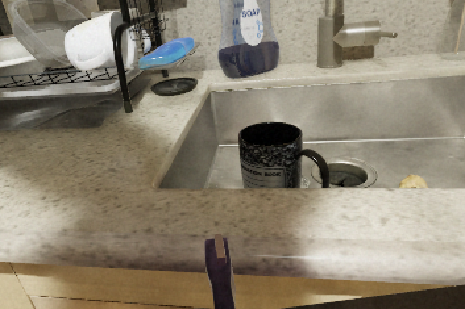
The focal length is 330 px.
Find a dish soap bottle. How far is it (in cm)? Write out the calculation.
Location: (246, 13)
Edge pixels: (219, 12), (269, 12)
Span in pixels = 269 - 219 = 50 px
True span ~ 10.4 cm
Depth = focal length * true span / span in pixels = 330 * 10.4 / 50 = 68.6 cm
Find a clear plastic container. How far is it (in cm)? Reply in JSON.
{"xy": [40, 33], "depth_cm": 66.9}
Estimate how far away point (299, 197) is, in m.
0.32
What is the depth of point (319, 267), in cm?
25.2
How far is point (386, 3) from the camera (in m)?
0.69
